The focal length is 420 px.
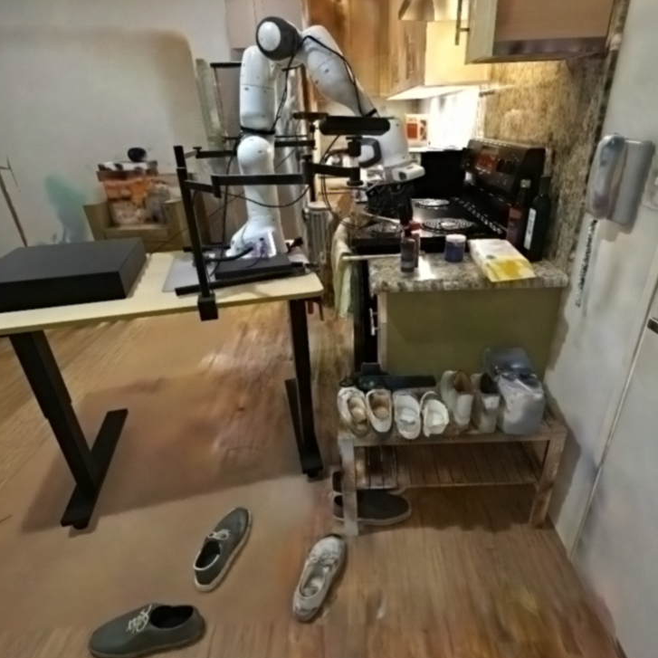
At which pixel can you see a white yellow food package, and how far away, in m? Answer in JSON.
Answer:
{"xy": [492, 254], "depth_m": 1.308}

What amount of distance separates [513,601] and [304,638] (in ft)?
2.061

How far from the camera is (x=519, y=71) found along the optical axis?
1.611 metres

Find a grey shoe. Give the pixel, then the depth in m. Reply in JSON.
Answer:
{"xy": [171, 630], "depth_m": 1.174}

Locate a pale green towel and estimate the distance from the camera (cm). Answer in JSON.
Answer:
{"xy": [345, 289], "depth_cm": 172.4}

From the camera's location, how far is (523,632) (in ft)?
3.762

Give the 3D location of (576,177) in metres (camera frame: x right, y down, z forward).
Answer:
(0.728, -0.440, 1.204)

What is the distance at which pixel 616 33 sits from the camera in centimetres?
100.8

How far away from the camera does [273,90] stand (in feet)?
4.438

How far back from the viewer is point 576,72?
1.198 meters

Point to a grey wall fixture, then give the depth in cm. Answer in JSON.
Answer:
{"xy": [610, 163], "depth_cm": 96.2}

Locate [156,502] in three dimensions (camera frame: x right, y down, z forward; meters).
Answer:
(-0.666, 0.679, 1.679)

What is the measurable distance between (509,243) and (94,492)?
69.27 inches

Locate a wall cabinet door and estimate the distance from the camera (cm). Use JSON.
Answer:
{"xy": [478, 23], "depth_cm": 112.8}

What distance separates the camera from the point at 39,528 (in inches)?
63.62

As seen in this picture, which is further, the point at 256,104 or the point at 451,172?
the point at 451,172

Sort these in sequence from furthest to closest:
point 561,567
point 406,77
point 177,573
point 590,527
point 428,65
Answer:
point 406,77 → point 428,65 → point 177,573 → point 561,567 → point 590,527

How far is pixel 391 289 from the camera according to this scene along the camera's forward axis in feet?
4.298

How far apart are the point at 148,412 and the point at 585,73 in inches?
88.71

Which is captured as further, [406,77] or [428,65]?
[406,77]

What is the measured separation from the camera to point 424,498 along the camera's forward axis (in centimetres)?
159.2

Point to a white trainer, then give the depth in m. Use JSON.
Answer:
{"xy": [400, 399], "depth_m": 1.349}

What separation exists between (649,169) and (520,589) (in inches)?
47.93
